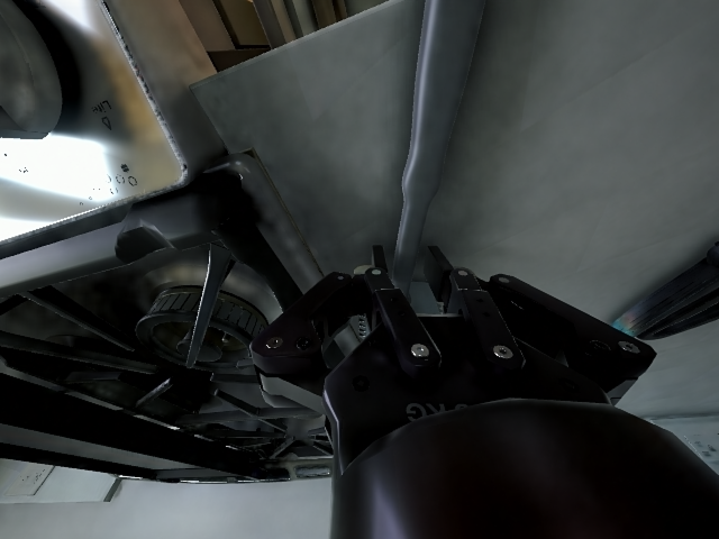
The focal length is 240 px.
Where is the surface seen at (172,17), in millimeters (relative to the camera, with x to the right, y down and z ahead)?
(-85, -115, 109)

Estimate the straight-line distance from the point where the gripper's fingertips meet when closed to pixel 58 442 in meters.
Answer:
0.506

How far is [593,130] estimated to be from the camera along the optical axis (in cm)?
12.1

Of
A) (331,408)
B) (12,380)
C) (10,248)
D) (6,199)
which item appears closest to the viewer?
(331,408)

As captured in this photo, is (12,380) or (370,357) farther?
(12,380)

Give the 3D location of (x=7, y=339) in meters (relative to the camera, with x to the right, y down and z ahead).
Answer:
(-0.270, 0.054, 0.184)

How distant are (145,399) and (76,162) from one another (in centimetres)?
27.1

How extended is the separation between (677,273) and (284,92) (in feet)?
1.006

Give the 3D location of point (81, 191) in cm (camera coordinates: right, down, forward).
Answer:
(-12.8, -3.6, 11.0)

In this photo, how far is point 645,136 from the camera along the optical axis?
0.402ft

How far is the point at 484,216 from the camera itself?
0.155 meters

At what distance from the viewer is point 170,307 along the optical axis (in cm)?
21.6

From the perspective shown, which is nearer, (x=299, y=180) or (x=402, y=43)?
(x=402, y=43)

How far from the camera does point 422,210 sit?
13.0 cm

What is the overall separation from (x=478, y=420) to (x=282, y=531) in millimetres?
685

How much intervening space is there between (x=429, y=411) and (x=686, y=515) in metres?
0.041

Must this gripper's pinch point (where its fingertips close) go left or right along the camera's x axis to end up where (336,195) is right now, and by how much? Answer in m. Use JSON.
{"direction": "left", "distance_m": 0.045}

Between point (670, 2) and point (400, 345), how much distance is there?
6.47 inches

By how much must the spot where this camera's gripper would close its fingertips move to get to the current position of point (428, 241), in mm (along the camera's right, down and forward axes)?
(18, -11, 0)

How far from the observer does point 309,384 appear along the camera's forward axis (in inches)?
2.99

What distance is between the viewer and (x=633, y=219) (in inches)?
6.12

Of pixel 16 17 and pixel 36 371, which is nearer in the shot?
pixel 16 17

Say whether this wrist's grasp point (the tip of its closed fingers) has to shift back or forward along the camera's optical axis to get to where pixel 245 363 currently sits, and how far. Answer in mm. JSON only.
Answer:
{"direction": "forward", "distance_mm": 36}

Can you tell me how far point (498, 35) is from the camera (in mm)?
98

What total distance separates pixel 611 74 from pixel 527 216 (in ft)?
0.233

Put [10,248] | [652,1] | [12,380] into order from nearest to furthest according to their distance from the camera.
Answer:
[652,1] < [10,248] < [12,380]

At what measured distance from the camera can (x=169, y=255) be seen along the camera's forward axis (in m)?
0.211
